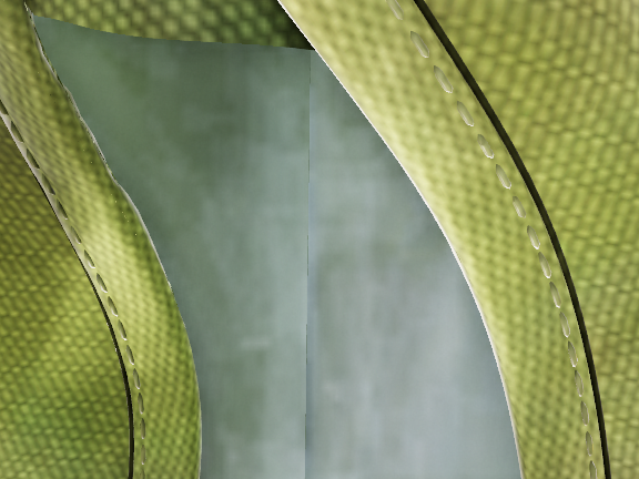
### Which lies at a shorter distance from the camera: point (358, 254) or point (75, 197)?
Point (75, 197)

### In this picture, how far from the camera is point (73, 155)?
About 6 cm

### Is point (205, 34) nearer to the point the photo was taken from than point (41, 404)? Write 1 for yes and 0 for no.
1

### What distance is point (131, 55) from the camera at?
About 10 cm

### What's the range from the camera to point (134, 193)?
About 10 cm

